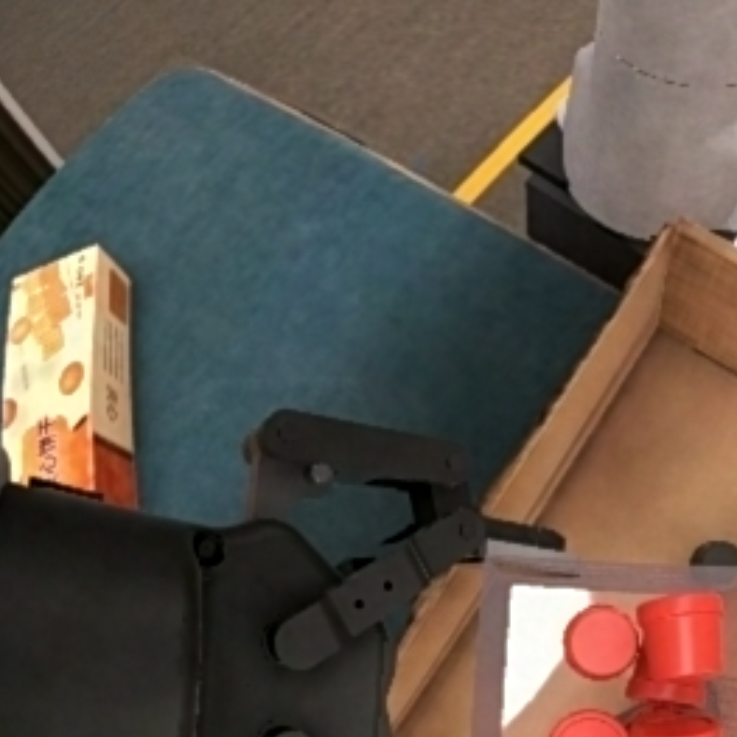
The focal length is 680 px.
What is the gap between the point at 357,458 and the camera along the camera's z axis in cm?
17.3

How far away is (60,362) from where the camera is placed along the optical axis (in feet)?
1.52

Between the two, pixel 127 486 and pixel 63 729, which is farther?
pixel 127 486

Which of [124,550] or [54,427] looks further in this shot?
[54,427]

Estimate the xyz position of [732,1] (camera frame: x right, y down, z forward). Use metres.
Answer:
(0.164, -0.185, 0.265)

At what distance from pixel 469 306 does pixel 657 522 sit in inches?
7.53

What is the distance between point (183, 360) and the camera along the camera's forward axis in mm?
501

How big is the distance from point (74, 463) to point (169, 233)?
21.2cm

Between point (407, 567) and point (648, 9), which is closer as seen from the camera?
point (407, 567)

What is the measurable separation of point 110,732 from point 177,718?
0.01 meters

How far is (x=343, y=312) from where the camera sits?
19.03 inches

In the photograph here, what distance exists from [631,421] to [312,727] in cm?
31.6

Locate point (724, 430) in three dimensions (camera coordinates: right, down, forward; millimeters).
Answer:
(222, 38, 385)

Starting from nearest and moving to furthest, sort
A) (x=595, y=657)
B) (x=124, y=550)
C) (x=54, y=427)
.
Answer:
(x=124, y=550), (x=595, y=657), (x=54, y=427)

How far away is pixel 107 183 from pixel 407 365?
1.154 ft

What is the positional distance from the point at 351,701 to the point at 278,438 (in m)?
0.07

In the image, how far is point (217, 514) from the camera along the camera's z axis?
1.475 ft

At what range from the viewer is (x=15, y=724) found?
4.08 inches

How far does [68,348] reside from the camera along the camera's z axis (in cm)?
46.5

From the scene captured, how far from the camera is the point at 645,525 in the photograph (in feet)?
1.23

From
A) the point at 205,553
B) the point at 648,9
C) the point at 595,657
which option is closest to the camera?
the point at 205,553

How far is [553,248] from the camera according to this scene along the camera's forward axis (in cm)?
54.6

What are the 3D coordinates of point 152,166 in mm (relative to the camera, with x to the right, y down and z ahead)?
(-204, -179, 590)
